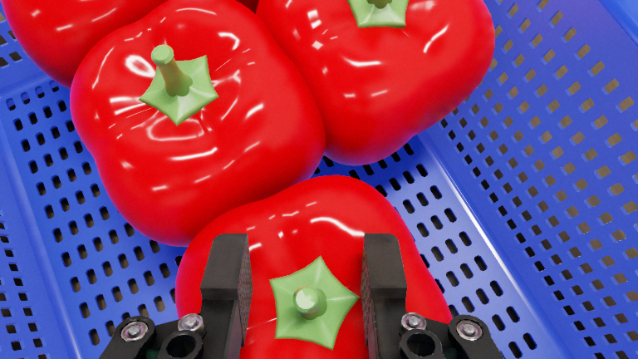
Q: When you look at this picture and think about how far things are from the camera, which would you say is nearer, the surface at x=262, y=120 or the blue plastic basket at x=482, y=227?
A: The surface at x=262, y=120
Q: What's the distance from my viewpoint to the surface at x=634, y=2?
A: 14.2 centimetres
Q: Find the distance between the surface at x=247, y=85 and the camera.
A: 14.5 centimetres
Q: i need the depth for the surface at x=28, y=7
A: 16.0 centimetres
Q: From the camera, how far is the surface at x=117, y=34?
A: 15.4 centimetres
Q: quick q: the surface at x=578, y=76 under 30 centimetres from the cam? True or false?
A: True
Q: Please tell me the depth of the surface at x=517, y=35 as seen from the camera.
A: 17.5 centimetres
